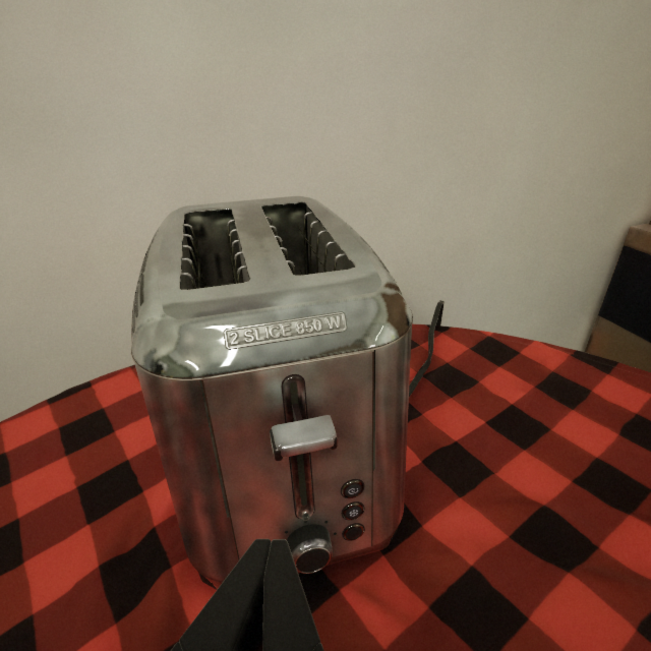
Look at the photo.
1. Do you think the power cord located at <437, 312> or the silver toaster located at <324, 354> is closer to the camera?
The silver toaster.
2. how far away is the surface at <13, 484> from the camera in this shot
0.342 meters.
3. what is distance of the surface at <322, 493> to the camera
0.239 meters.
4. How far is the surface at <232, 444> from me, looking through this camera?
0.209 meters.
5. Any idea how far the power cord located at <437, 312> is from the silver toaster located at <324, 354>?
0.376 meters.
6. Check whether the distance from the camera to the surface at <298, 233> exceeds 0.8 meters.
No.
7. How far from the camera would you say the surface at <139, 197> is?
0.472 meters.
